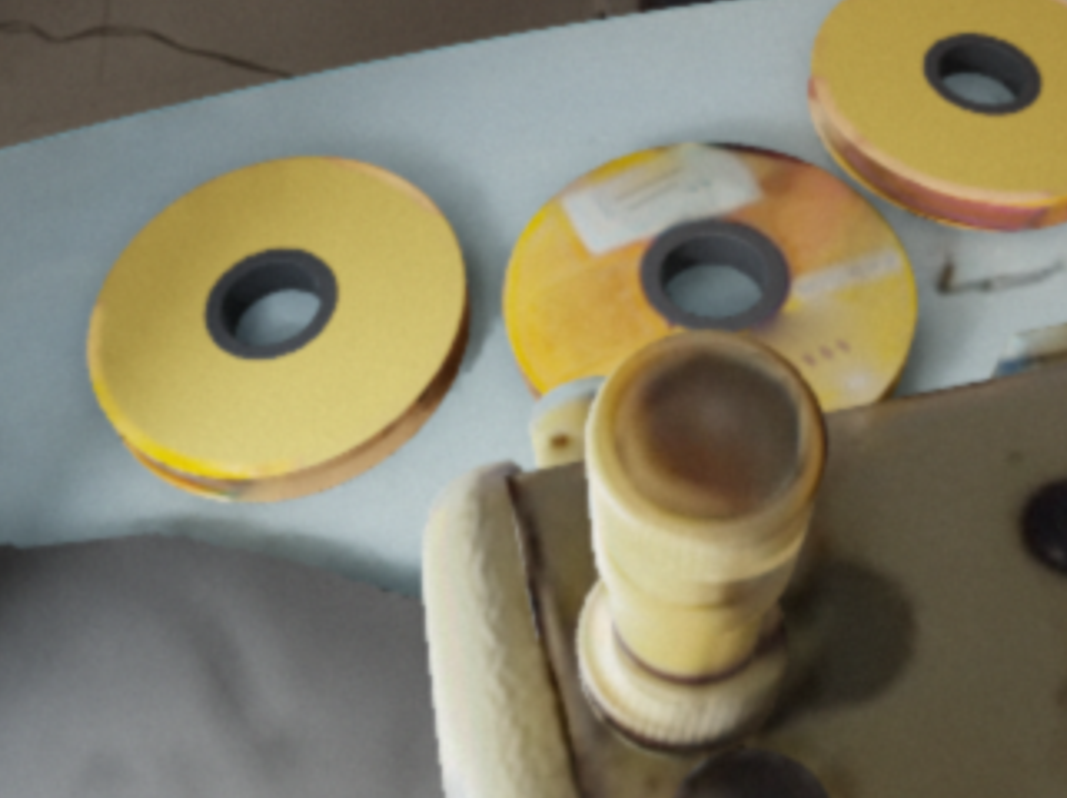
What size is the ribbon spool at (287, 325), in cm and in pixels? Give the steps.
True size ~ 11.9 cm
Endpoints: (106, 416), (458, 241)
Apparent size = sqrt((458 - 106)**2 + (416 - 241)**2) = 393 px
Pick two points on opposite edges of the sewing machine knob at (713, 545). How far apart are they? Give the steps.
True size ~ 1.3 cm
Endpoints: (591, 541), (800, 548)
Apparent size = sqrt((800 - 591)**2 + (548 - 541)**2) = 209 px
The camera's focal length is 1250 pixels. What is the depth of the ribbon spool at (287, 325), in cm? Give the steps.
Depth = focal length * true size / apparent size = 1250 * 11.9 / 393 = 37.8 cm
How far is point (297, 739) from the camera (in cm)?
29.0
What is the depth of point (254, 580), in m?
0.316
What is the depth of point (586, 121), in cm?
42.5
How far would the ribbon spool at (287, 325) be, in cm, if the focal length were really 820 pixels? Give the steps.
Depth = focal length * true size / apparent size = 820 * 11.9 / 393 = 24.8 cm
